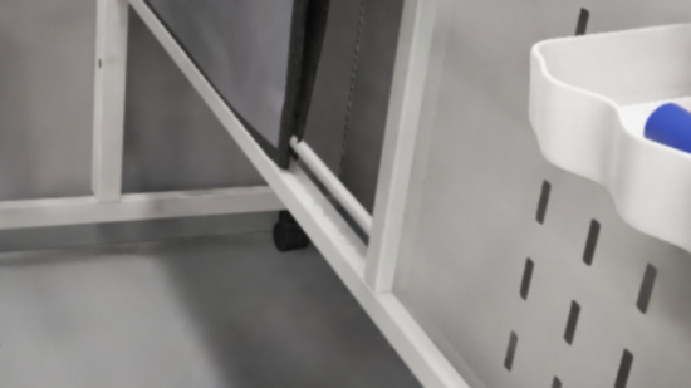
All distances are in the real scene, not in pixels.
Q1. distance from point (138, 308) to point (342, 175)?
A1. 0.36 metres

Q2. Which is the more faraway one, point (677, 261) or point (342, 175)?
A2. Point (342, 175)

Q3. How far is point (545, 74) located from point (677, 261)?
A3. 0.12 metres

Q4. How much distance lies between point (343, 18) and point (226, 204), point to point?
A4. 0.28 metres

Q5. Need depth of point (226, 204) from the camera.
A5. 1.46 metres

Q6. closest to cam between point (545, 74) and point (343, 18)?
A6. Point (545, 74)

